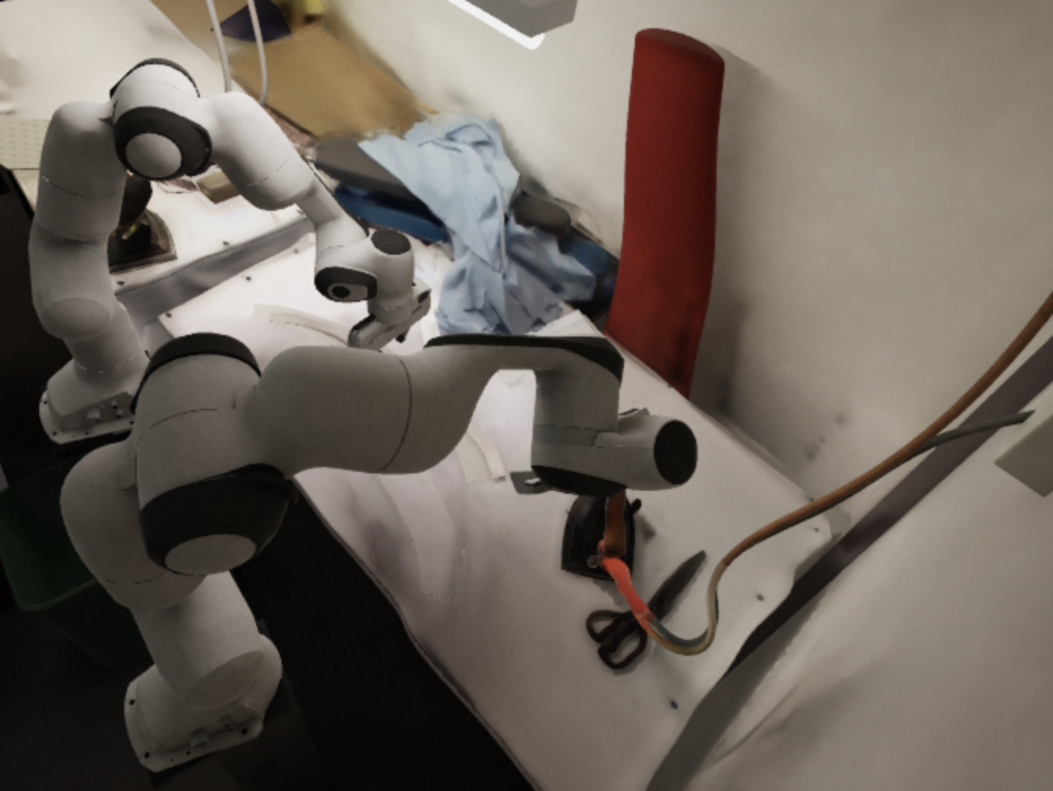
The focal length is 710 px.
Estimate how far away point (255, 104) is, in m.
1.02
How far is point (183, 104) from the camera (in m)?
0.97
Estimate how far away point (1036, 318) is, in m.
0.65
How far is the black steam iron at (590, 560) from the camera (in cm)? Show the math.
True span ≈ 13.5 cm
Opposite edges: (561, 564), (634, 556)
Apparent span = √((634 − 561)² + (564 − 556)²) = 73 px
Distance = focal length × true span / apparent span = 710 × 13.5 / 73 = 131.3 cm
